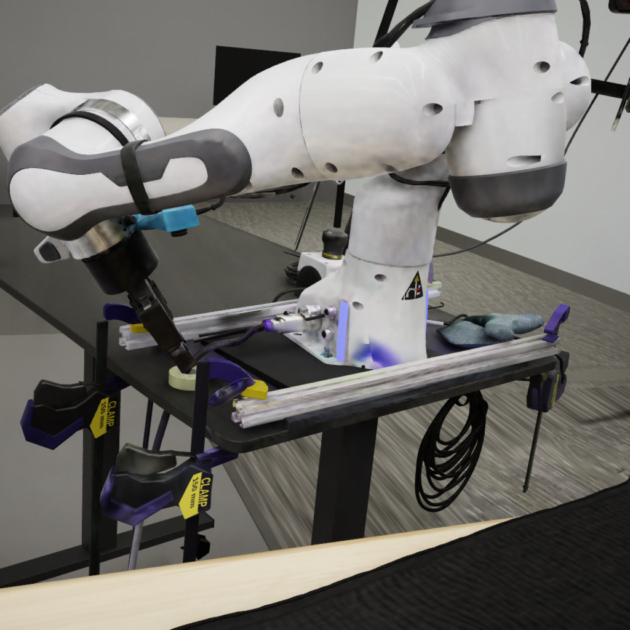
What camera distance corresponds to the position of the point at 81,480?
102.56 inches

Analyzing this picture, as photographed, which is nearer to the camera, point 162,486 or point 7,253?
point 162,486

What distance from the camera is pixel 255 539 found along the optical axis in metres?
2.385

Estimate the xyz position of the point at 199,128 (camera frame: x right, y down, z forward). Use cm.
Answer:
(-9.9, -15.8, 74.7)

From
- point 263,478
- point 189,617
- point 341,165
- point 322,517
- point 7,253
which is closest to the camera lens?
point 189,617

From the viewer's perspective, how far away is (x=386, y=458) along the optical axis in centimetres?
292.9

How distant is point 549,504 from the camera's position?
2.726 meters

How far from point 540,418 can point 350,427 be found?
0.343 meters

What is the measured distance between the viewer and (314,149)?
729 millimetres

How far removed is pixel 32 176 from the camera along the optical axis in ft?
2.620

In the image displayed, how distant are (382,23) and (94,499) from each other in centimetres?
99.0

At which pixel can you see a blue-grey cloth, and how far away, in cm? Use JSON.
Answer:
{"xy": [495, 330], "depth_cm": 122.6}

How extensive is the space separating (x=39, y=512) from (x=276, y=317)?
1546mm

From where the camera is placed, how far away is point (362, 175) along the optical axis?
0.746 metres

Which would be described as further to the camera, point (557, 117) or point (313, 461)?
point (313, 461)

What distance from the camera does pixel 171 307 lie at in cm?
134.9

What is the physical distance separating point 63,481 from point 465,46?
2.184m

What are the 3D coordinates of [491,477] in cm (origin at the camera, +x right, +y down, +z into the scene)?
(57.6, 52.9, 287.0)
